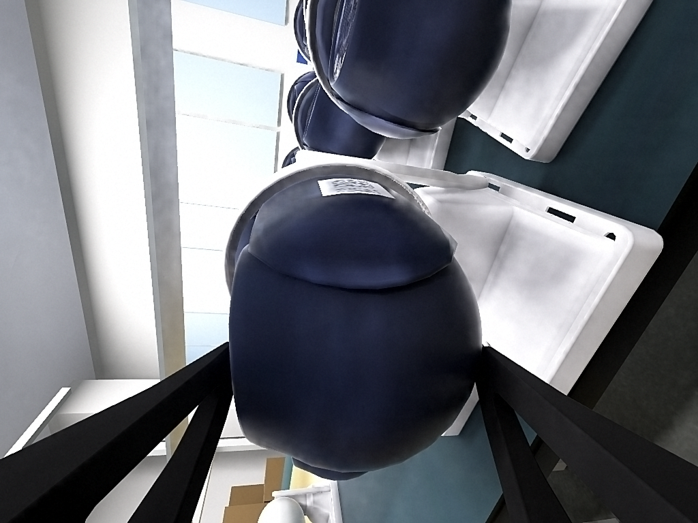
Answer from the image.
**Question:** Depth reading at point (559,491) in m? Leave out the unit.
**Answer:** 1.039

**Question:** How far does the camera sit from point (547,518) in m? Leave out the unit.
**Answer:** 0.077

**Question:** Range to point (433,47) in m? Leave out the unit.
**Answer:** 0.134

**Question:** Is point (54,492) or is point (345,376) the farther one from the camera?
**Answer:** point (345,376)

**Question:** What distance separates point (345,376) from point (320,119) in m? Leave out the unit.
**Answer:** 0.289

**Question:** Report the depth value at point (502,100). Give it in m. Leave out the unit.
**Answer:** 0.257

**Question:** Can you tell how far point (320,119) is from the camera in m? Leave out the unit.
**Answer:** 0.308

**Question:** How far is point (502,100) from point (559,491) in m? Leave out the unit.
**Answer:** 1.331

